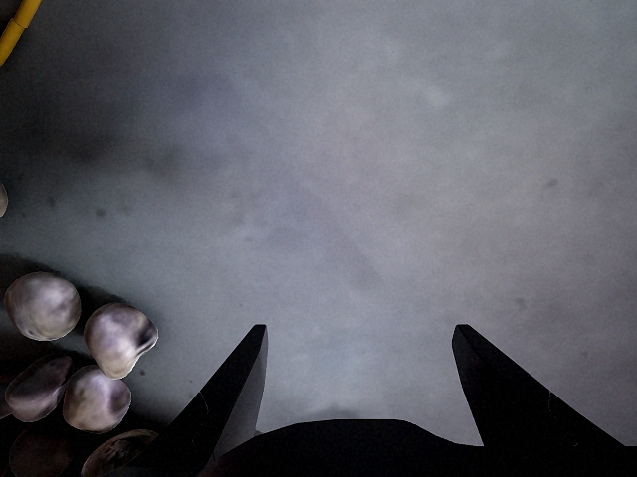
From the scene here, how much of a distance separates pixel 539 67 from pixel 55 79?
239 mm

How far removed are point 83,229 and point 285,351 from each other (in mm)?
140

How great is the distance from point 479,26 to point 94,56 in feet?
0.612

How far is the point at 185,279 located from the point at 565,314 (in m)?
0.224

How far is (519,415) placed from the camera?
9.2 cm

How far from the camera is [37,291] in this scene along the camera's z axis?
19.9 cm

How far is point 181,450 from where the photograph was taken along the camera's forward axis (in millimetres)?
78

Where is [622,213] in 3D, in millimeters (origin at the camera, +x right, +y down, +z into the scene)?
(159, -13, 189)

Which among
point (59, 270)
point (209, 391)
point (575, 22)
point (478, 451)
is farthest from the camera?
point (59, 270)

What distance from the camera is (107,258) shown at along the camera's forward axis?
0.708 ft

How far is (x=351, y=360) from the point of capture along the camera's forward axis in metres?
0.228

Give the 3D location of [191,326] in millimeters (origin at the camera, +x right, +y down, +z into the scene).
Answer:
(-80, 55, 227)

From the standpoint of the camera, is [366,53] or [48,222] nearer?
[366,53]

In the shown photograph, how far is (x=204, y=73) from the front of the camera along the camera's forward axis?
0.180m

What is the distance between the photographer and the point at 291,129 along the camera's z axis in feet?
0.610

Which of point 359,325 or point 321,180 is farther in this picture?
point 359,325

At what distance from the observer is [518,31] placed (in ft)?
0.544
